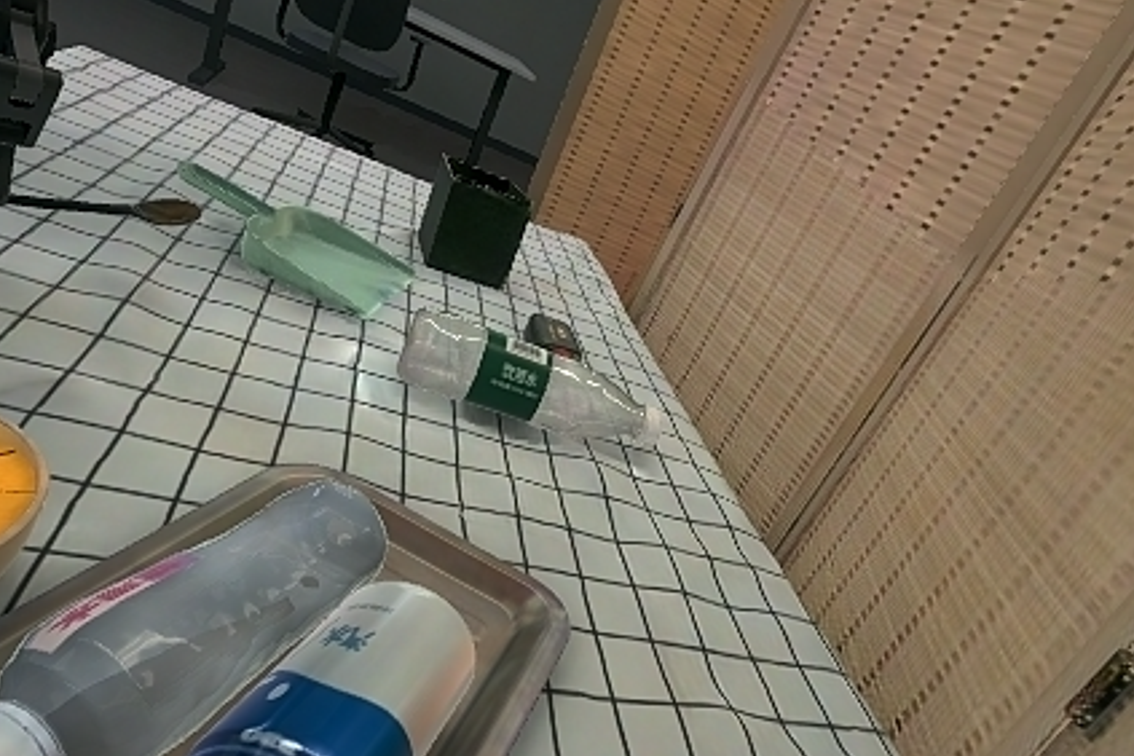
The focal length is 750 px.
<question>The green dustpan seen at (352, 258) to the translucent bottle seen at (250, 604), how far in cm? Number only.</question>
<answer>52.2</answer>
<question>For a two-finger grasp, how wide is the black box seen at (483, 215) in cm? Number only.</question>
<answer>11.3</answer>
